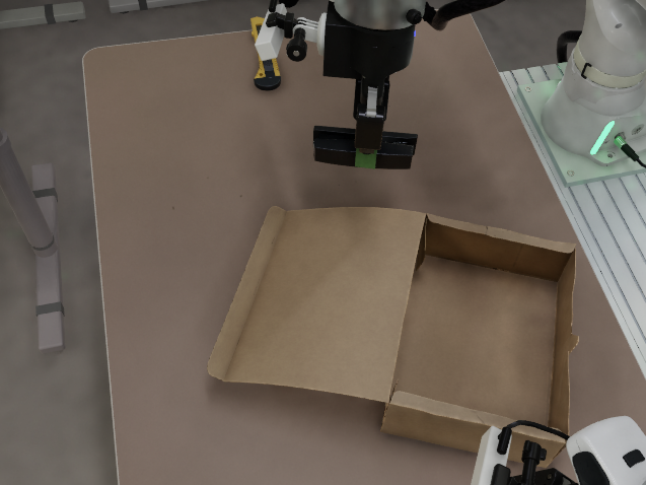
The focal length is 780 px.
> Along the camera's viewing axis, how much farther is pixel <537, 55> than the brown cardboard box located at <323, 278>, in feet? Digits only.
5.1
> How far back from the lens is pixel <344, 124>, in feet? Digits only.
3.6
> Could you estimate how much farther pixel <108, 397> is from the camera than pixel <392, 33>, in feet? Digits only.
3.5
